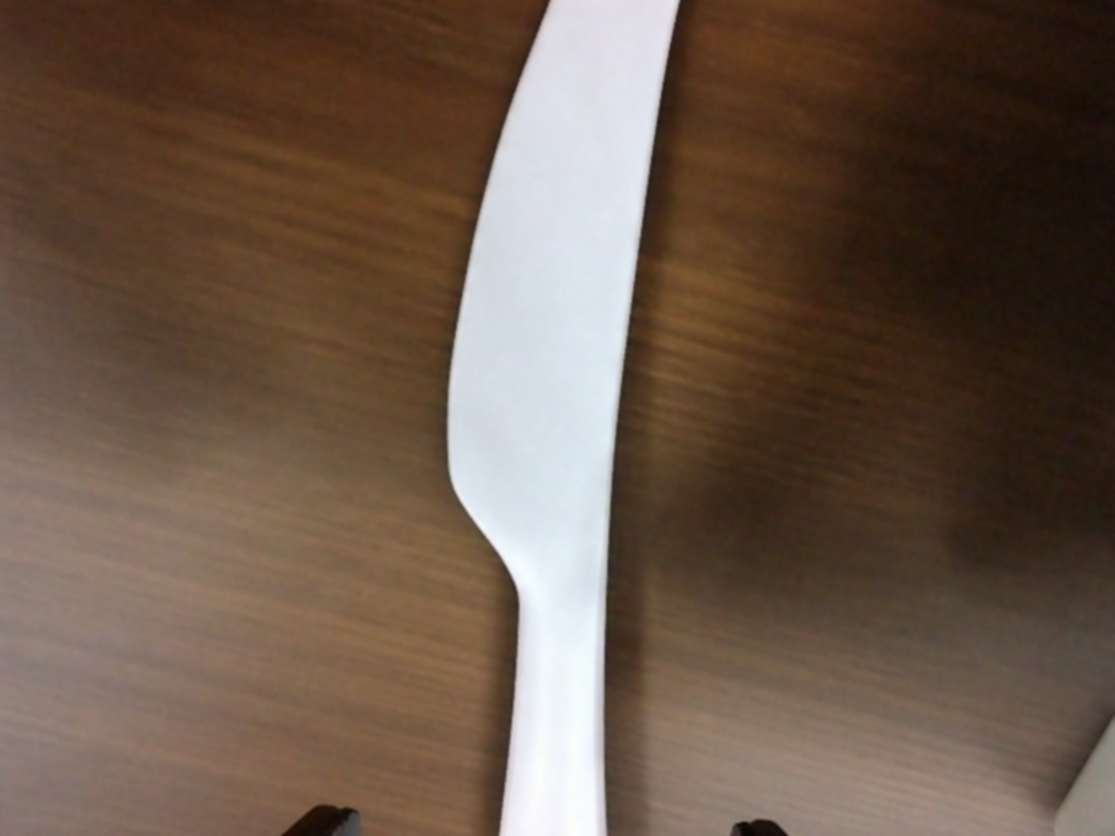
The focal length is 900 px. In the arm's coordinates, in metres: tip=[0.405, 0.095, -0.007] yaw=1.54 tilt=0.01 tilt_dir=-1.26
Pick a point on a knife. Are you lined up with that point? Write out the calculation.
Knife: pixel (565, 134)
Going straight down, the gripper lands at: (551, 689)
Gap right in the image ≈ 0.000 m
Gap up in the image ≈ 0.071 m
Image right, in the arm's axes = (cos(yaw), sin(yaw)) = (cos(1.54), sin(1.54)) = (0.031, 1.000)
Image up, in the arm's axes = (-sin(yaw), cos(yaw)) = (-1.000, 0.031)
Move = gap right × image right + gap up × image up = 0.000 × (0.031, 1.000) + 0.071 × (-1.000, 0.031) = (-0.071, 0.002) m
Target = tip + move = (0.405, 0.095) + (-0.071, 0.002) = (0.334, 0.097) m
Distance to move = √((-0.071)² + 0.002²) = 0.071 m
Lined up (within 0.02 m)? 0.071 ≥ 0.02, so no
